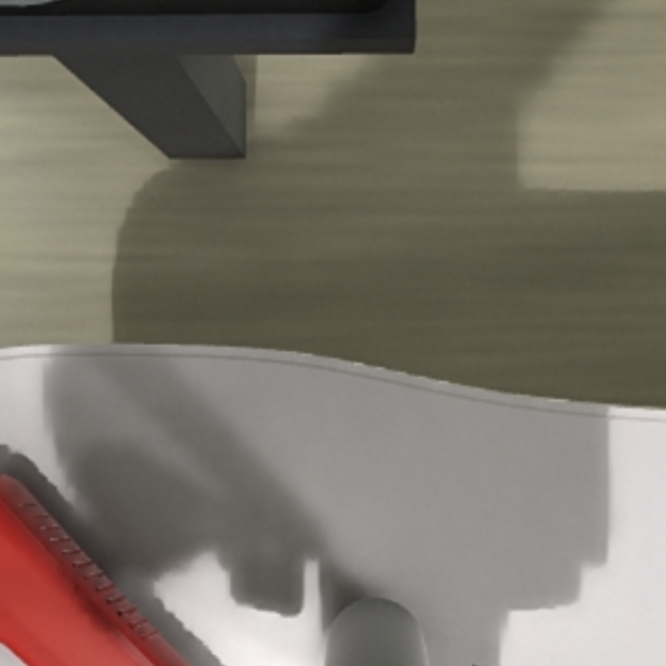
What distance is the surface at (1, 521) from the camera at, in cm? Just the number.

20.2

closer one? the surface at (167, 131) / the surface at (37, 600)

surface at (37, 600)

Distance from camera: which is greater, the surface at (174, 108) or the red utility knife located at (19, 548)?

surface at (174, 108)

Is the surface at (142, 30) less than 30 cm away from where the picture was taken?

Yes.

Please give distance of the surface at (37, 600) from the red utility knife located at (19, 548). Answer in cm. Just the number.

1.4

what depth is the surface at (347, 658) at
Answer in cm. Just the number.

17.9

